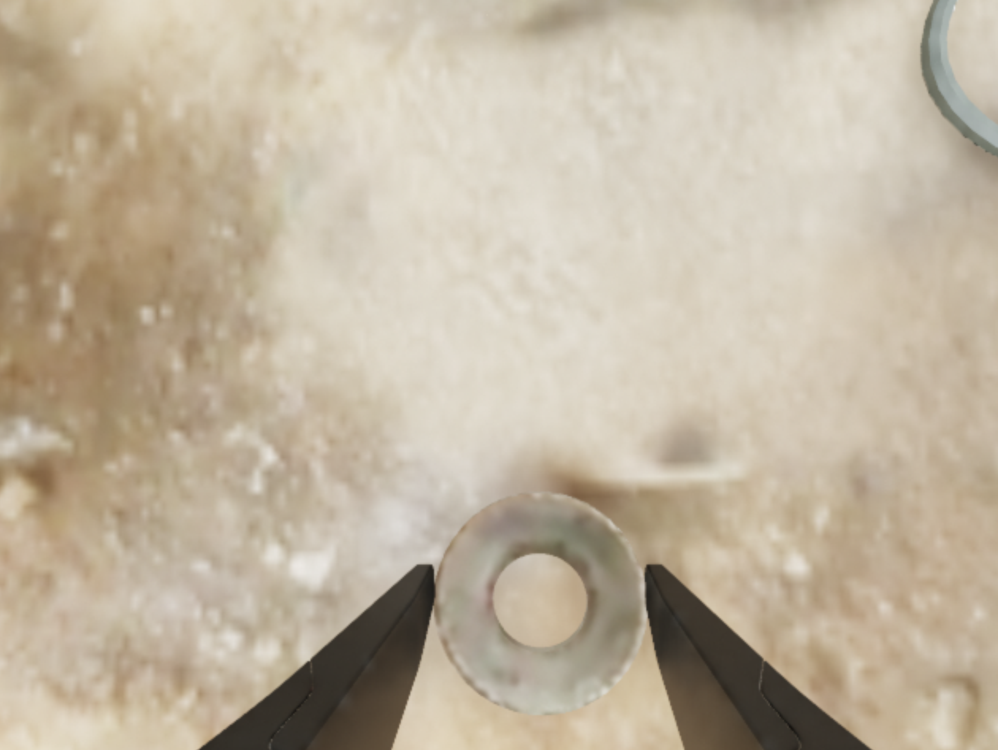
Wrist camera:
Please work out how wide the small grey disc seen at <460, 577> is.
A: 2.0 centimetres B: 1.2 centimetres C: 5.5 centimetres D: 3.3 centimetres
C
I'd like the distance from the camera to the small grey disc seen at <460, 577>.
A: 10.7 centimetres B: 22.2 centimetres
A
